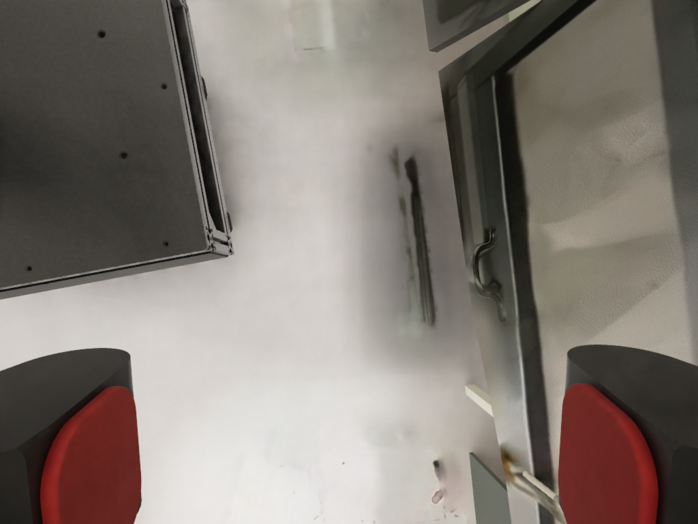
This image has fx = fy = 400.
[INFO] farther object (the surface at x=124, y=473 | the surface at x=54, y=503): surface at x=124, y=473
[INFO] the surface at x=639, y=510 camera distance (m): 0.063
[INFO] which farther the surface at x=39, y=179 vs the surface at x=591, y=433: surface at x=39, y=179
[INFO] greater camera distance (the surface at x=600, y=436, the surface at x=33, y=67): surface at x=33, y=67
